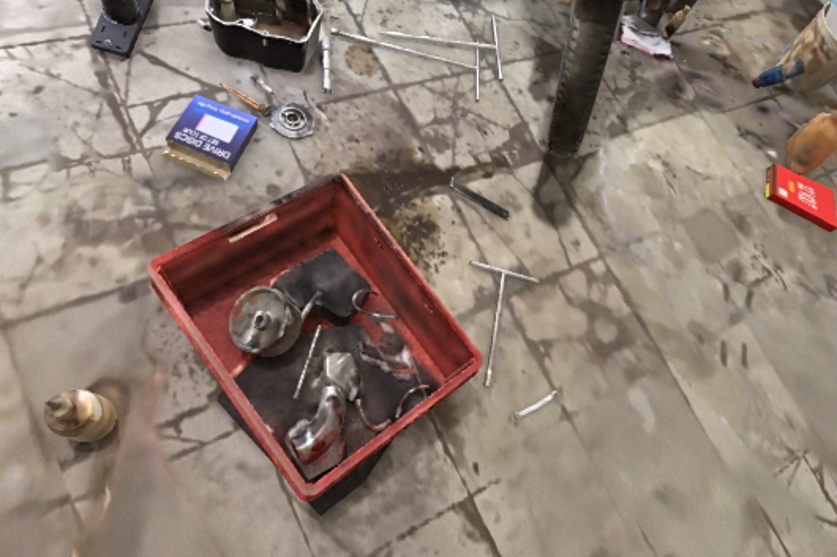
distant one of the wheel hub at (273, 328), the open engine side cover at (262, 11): open engine side cover
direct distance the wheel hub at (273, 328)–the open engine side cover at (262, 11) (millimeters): 790
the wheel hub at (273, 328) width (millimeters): 122
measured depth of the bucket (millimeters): 1450
